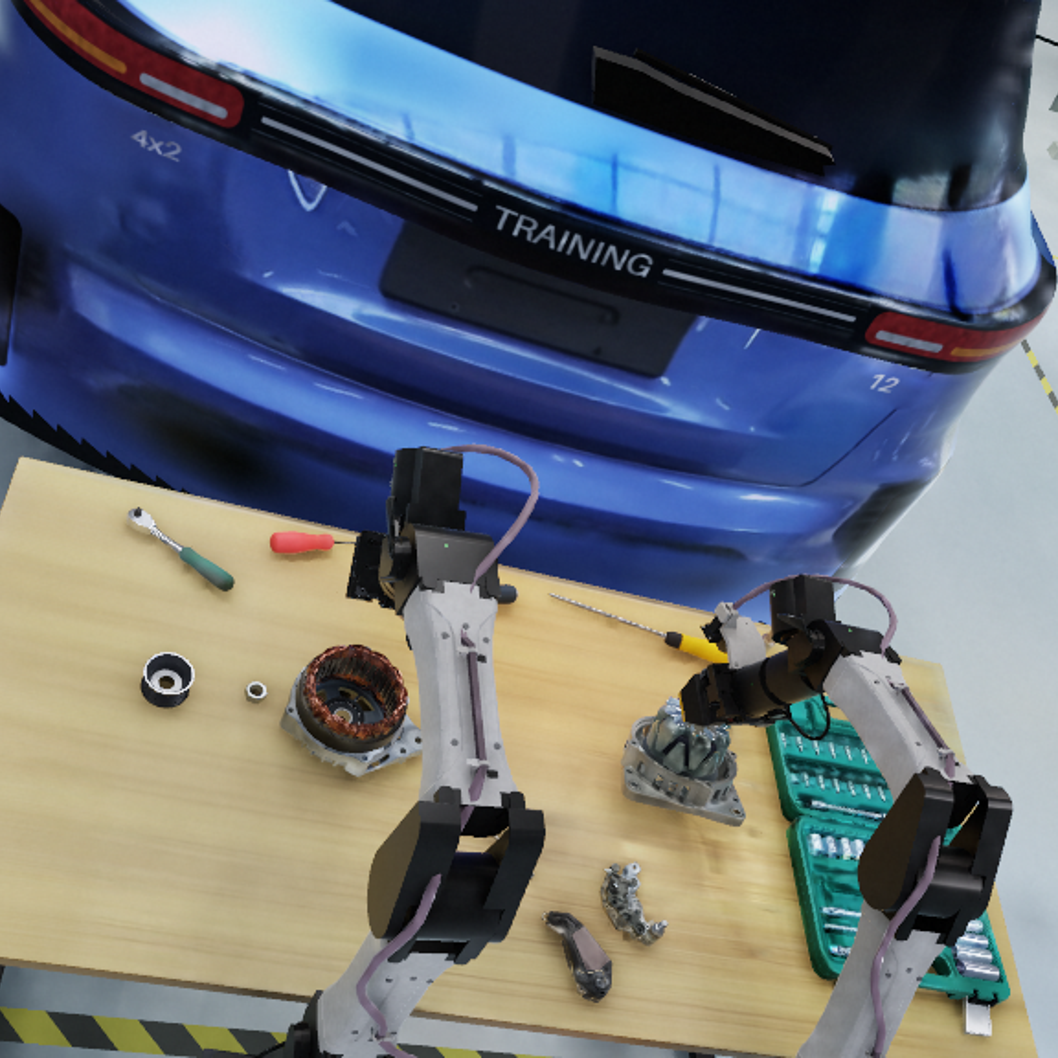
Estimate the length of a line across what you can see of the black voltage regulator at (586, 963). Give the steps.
Physical size ≈ 9.4 cm
Opposite edges: (564, 913), (602, 997)
Size in the image = √((602 − 564)² + (997 − 913)²) = 92 px
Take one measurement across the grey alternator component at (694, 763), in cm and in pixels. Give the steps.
Physical size ≈ 14.0 cm
Opposite edges: (624, 746), (736, 774)
Size in the image = √((736 − 624)² + (774 − 746)²) = 115 px
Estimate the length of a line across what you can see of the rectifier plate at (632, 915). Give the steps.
Physical size ≈ 9.3 cm
Opposite edges: (610, 867), (650, 945)
Size in the image = √((650 − 610)² + (945 − 867)²) = 88 px
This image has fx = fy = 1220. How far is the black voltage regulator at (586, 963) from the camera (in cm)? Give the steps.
Distance = focal length × physical size ÷ size in the image = 1220 × 9.4 ÷ 92 = 124.7 cm
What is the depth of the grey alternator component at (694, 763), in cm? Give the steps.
Distance = focal length × physical size ÷ size in the image = 1220 × 14.0 ÷ 115 = 148.5 cm
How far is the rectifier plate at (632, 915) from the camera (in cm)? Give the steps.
Distance = focal length × physical size ÷ size in the image = 1220 × 9.3 ÷ 88 = 128.9 cm
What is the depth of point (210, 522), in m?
1.539
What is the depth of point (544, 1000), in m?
1.270
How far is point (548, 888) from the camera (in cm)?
135.7
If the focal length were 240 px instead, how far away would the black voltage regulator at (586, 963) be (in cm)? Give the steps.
Distance = focal length × physical size ÷ size in the image = 240 × 9.4 ÷ 92 = 24.5 cm
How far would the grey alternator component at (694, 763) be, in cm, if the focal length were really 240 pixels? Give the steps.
Distance = focal length × physical size ÷ size in the image = 240 × 14.0 ÷ 115 = 29.2 cm
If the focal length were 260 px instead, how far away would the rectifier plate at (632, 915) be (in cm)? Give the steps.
Distance = focal length × physical size ÷ size in the image = 260 × 9.3 ÷ 88 = 27.5 cm
